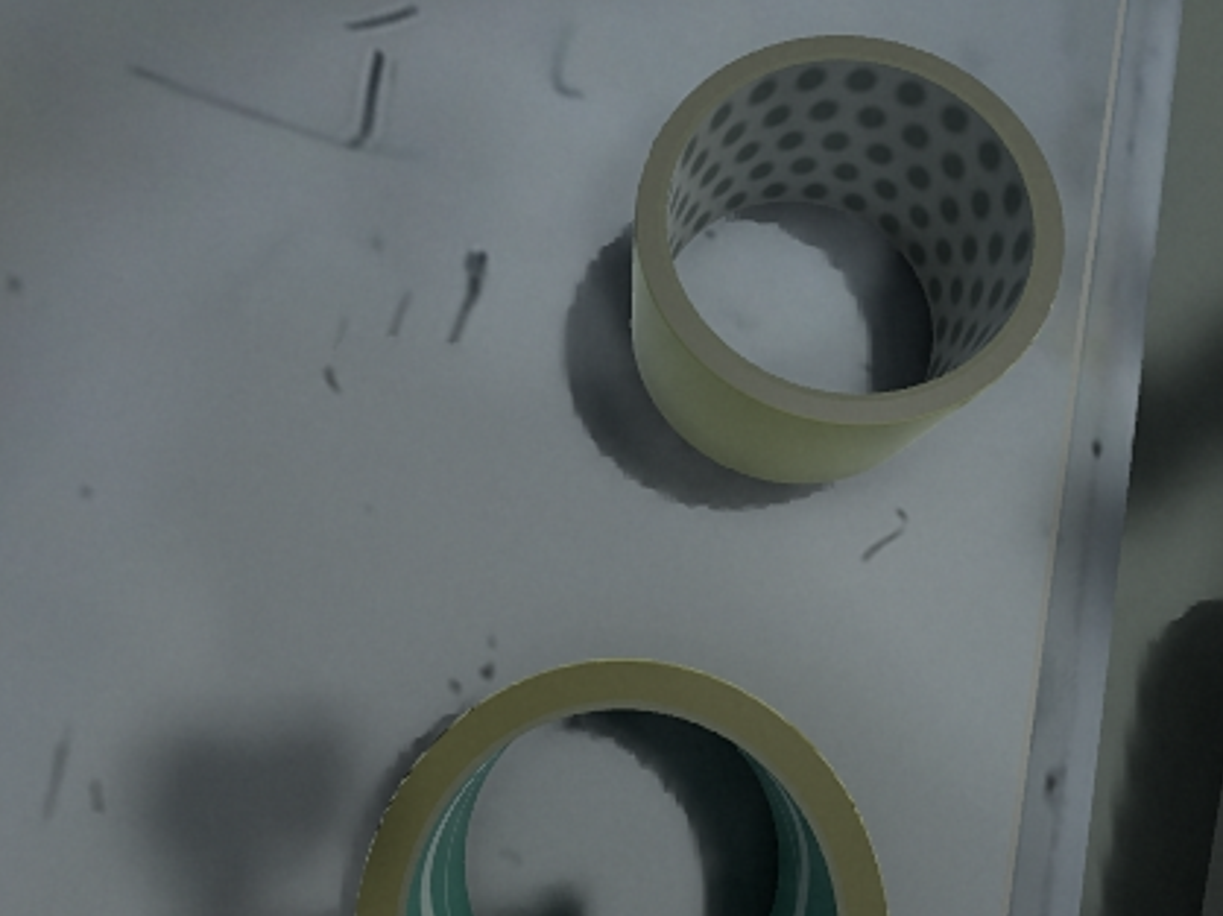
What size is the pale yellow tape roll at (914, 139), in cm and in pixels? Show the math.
Actual span ≈ 9.5 cm
Edges: (848, 35), (848, 476)
Span in pixels = 476 - 35 = 441 px
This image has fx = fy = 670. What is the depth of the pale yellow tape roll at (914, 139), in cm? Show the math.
Distance from the camera = focal length · actual span / span in pixels = 670 · 9.5 / 441 = 14.4 cm
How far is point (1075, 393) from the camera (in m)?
0.180
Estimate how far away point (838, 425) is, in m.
0.131
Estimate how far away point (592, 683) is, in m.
0.123
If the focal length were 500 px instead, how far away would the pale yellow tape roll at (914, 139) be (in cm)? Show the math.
Distance from the camera = focal length · actual span / span in pixels = 500 · 9.5 / 441 = 10.8 cm
